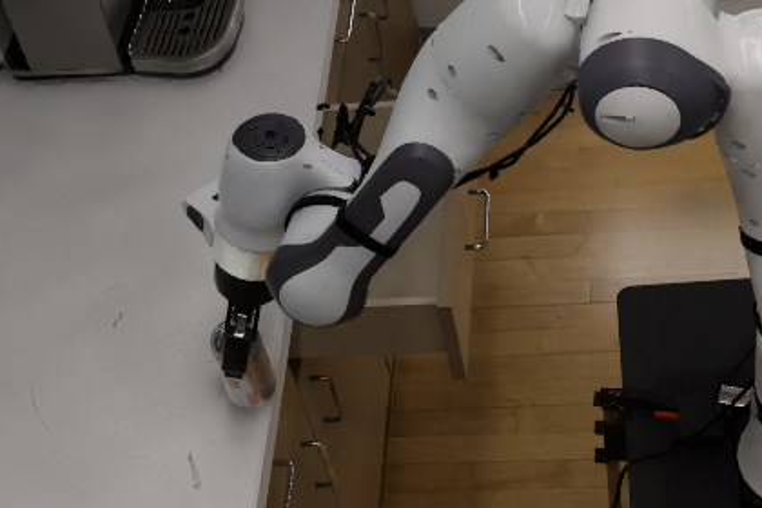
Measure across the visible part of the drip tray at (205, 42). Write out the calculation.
Actual span ≈ 15.1 cm
Edges: (131, 39), (237, 39)
Apparent span = 237 − 131 = 106 px
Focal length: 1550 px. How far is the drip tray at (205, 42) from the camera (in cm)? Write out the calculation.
Distance = focal length × actual span ÷ apparent span = 1550 × 15.1 ÷ 106 = 220.8 cm
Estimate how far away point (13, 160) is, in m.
2.147
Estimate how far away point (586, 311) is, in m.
2.908
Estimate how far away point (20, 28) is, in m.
2.159
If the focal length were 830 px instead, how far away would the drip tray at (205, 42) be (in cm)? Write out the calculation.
Distance = focal length × actual span ÷ apparent span = 830 × 15.1 ÷ 106 = 118.2 cm
